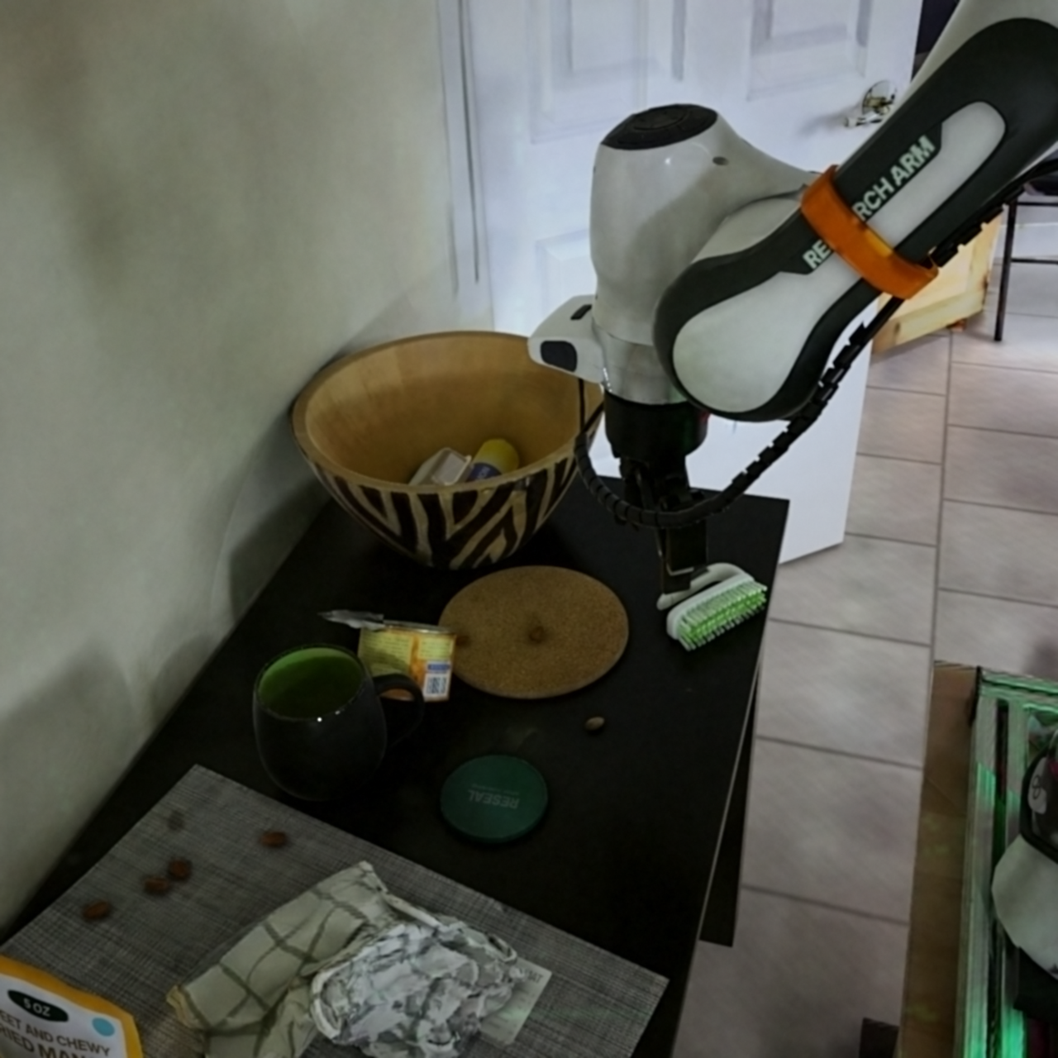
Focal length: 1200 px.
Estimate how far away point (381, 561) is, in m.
1.249
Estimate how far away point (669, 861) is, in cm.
92.7
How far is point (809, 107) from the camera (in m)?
1.815
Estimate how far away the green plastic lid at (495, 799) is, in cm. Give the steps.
True size ≈ 8.7 cm
Endpoints: (440, 799), (546, 799)
Apparent size = 546 - 440 = 106 px
Depth = focal length * true size / apparent size = 1200 * 8.7 / 106 = 98.5 cm
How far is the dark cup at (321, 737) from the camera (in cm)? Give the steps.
True size ≈ 12.1 cm
Endpoints: (296, 796), (357, 656)
Apparent size = sqrt((357 - 296)^2 + (796 - 656)^2) = 153 px
Depth = focal length * true size / apparent size = 1200 * 12.1 / 153 = 94.9 cm
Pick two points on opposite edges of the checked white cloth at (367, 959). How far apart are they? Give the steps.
True size ≈ 21.6 cm
Endpoints: (202, 959), (517, 959)
Apparent size = 517 - 202 = 315 px
